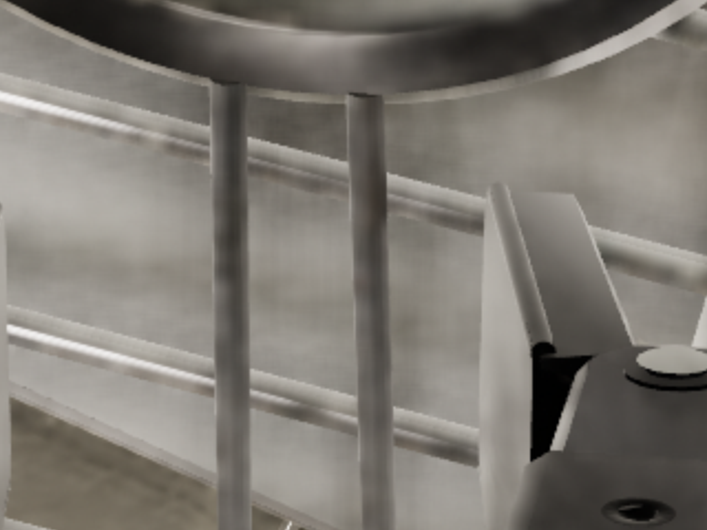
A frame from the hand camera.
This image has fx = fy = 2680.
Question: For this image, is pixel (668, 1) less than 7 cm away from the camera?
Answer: Nope.

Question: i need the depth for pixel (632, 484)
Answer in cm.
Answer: 12.3

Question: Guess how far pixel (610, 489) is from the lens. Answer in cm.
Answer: 12.3

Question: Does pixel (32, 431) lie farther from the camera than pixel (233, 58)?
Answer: Yep.

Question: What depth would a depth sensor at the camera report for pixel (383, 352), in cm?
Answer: 19.9

